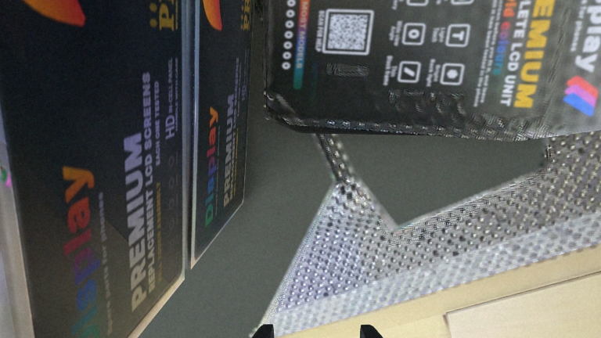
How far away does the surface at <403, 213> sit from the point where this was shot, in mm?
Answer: 295 mm
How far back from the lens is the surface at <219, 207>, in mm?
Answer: 251 mm
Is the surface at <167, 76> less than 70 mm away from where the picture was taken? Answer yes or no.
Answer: no
